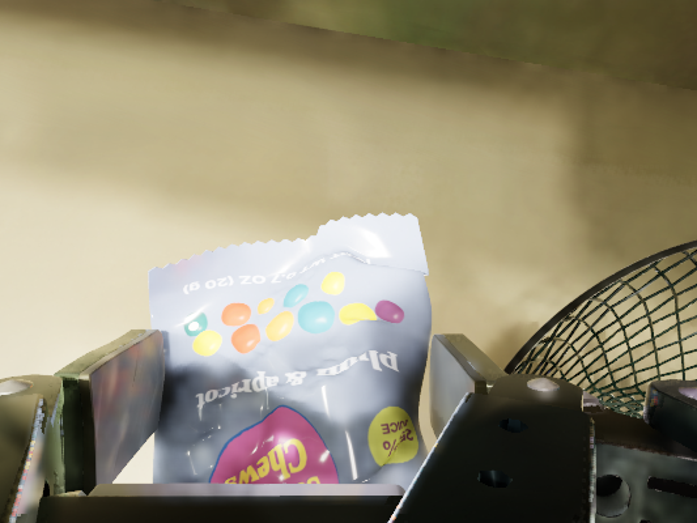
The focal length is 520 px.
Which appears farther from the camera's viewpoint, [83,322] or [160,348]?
[83,322]

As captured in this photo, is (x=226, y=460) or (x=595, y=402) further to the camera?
(x=226, y=460)

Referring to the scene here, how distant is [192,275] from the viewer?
119 millimetres

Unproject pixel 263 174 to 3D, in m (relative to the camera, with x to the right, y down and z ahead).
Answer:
(-0.049, -0.050, 0.297)

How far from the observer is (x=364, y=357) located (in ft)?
0.350

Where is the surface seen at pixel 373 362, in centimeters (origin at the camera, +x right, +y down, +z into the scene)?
(0.5, 2.1, 10.7)

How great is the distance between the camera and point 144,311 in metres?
0.262

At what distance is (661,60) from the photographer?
12.45 inches

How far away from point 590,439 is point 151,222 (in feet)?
0.899

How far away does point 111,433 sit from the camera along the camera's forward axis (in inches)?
3.47

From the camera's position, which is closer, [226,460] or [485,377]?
[485,377]

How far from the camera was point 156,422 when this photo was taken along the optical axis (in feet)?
0.366

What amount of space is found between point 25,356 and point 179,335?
181 millimetres

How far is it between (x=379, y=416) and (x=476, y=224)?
20.1cm

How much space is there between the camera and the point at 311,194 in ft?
0.959

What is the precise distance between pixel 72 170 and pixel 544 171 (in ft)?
0.899

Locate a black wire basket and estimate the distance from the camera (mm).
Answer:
[531,345], 151 mm

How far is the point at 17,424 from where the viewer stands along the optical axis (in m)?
0.047
